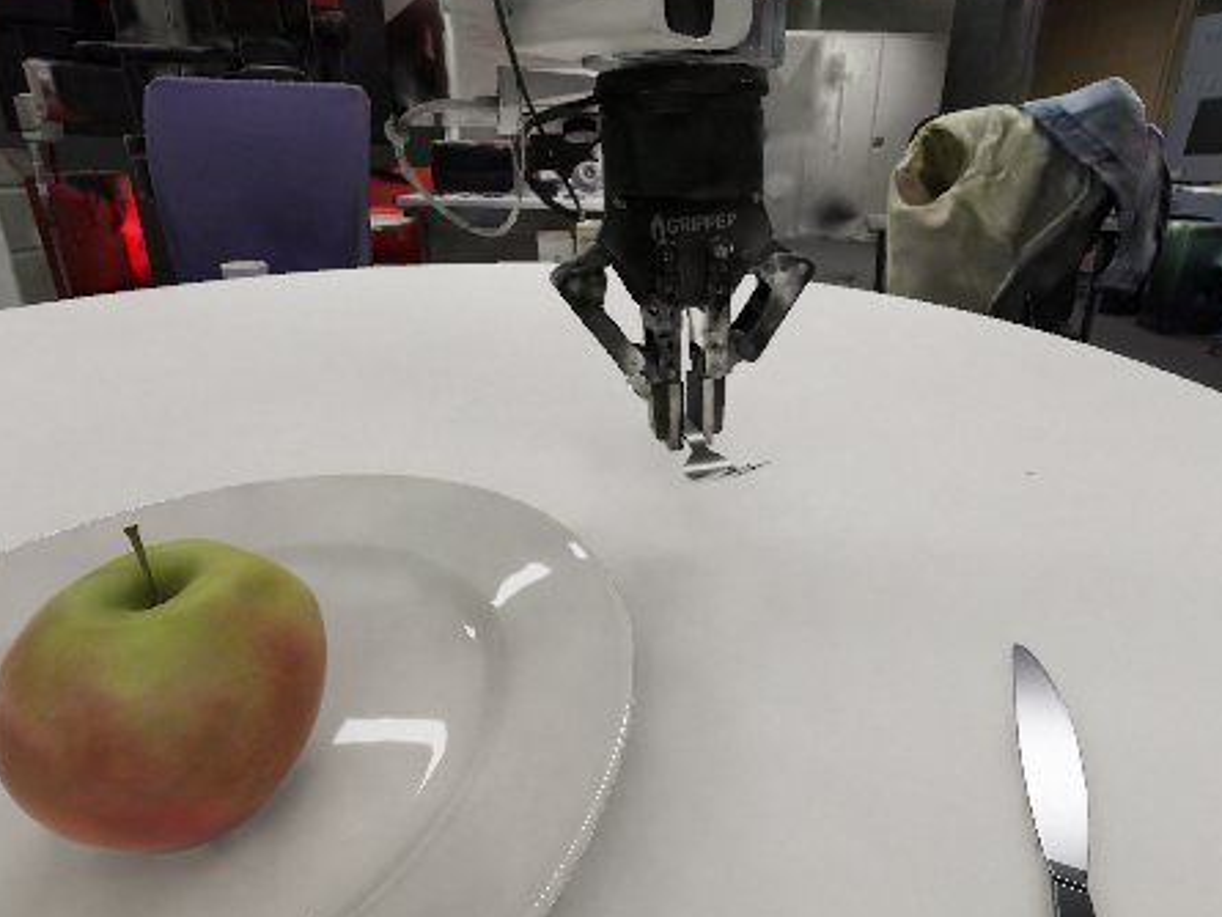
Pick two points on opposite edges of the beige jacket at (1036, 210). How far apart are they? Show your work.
Actual size ≈ 64.8 cm
Edges: (887, 243), (1171, 181)
Size in pixels = sqrt((1171 - 887)^2 + (243 - 181)^2) = 291 px
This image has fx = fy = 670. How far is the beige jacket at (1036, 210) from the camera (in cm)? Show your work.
Depth = focal length * actual size / size in pixels = 670 * 64.8 / 291 = 149.2 cm
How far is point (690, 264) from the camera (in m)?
0.31
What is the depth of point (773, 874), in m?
0.17
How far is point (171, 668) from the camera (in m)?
0.14
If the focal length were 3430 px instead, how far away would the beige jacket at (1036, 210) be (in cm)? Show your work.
Depth = focal length * actual size / size in pixels = 3430 * 64.8 / 291 = 763.8 cm
